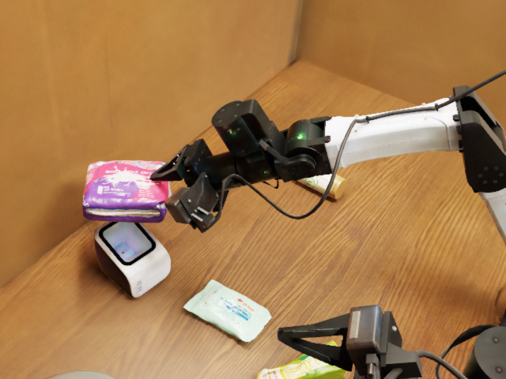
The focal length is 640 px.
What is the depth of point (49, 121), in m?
1.011
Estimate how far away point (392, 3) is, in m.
1.520
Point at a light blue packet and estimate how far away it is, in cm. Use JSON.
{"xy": [210, 308], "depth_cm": 106.7}
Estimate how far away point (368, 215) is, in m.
1.307
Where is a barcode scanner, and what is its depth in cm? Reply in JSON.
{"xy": [138, 260], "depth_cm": 108.3}
